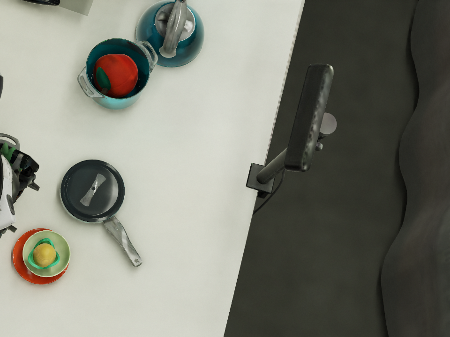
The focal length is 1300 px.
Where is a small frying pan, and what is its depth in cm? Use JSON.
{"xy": [123, 239], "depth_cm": 228.0}
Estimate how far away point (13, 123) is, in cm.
233.2
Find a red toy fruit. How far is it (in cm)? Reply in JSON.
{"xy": [116, 70], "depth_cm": 229.7}
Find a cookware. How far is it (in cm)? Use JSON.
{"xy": [82, 187], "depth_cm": 228.2}
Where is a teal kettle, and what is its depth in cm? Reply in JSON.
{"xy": [188, 47], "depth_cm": 235.6}
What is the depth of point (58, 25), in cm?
239.1
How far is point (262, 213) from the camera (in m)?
3.148
